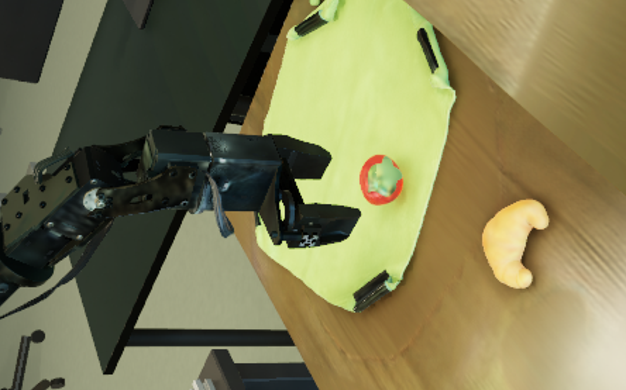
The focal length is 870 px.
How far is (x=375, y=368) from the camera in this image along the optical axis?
0.759 m

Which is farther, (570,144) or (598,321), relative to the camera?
(598,321)

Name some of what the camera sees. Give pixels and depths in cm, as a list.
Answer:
- red strawberry [379,172]: 73.0 cm
- orange croissant [505,241]: 61.3 cm

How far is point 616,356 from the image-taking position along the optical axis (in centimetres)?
55.0

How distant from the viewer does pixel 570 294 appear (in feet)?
1.923

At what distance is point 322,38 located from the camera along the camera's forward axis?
2.903ft

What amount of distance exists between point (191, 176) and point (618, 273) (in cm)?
28.0

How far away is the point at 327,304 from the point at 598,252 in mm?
321

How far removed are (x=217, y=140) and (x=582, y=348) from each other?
0.909ft

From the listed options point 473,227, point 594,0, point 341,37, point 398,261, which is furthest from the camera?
point 341,37

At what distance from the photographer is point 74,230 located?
1.803 feet

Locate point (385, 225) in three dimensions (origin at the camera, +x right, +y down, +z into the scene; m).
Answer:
(0.064, 0.027, 0.763)

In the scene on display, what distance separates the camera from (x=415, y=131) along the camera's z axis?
29.18 inches

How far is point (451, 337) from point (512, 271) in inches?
3.73

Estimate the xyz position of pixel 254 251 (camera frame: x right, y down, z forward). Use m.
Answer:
(-0.063, 0.061, 0.960)

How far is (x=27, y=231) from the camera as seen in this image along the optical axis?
0.543 metres

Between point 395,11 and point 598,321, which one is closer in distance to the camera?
point 598,321

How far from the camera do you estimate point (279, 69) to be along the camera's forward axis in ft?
3.136
